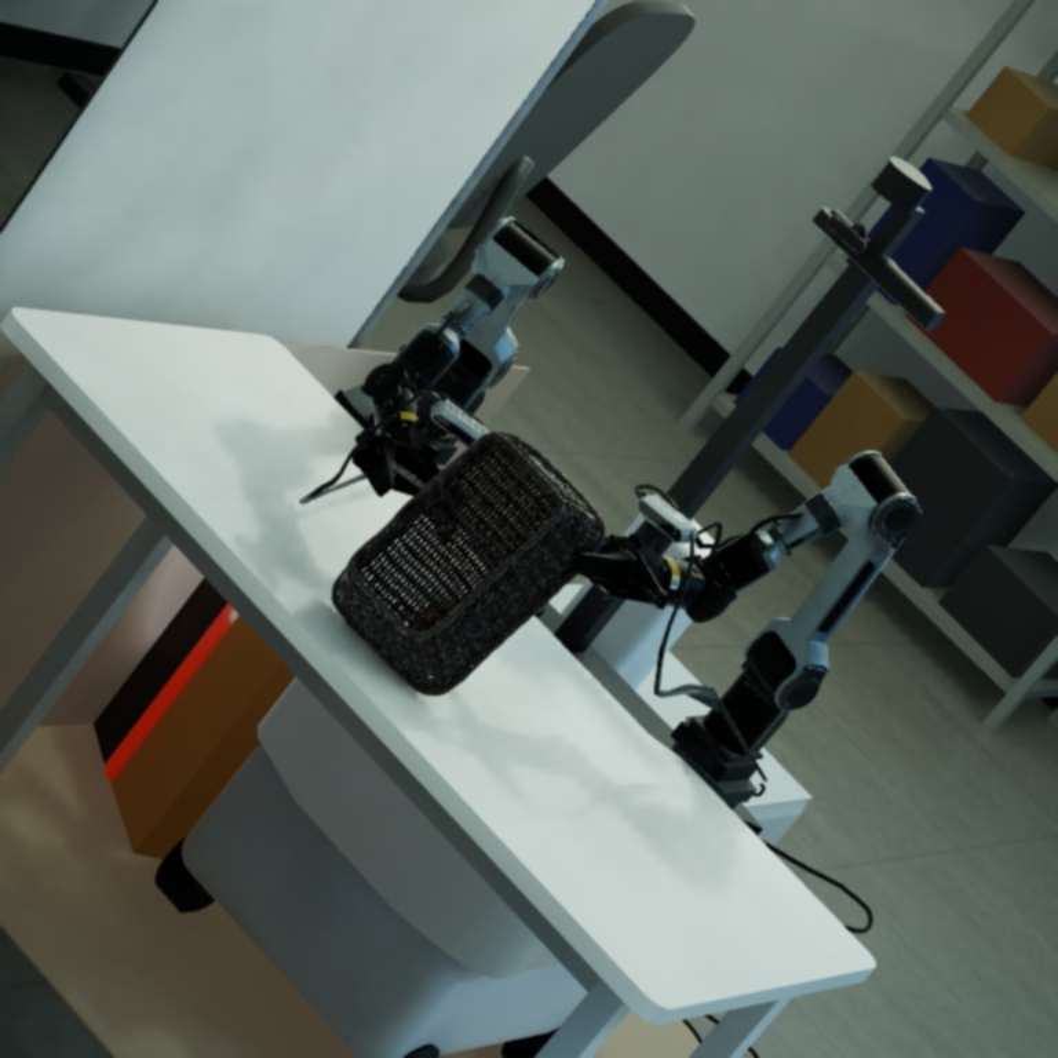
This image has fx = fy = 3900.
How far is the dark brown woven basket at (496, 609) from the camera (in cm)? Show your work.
Physical span ≈ 30.3 cm
Opposite edges: (373, 651), (560, 472)
Span in the image = √((560 - 373)² + (651 - 472)²) = 259 px
Depth = focal length · physical span / span in the image = 3900 · 30.3 / 259 = 456.3 cm
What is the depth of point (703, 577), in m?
4.682
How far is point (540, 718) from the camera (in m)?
4.715
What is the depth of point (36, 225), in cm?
471.6
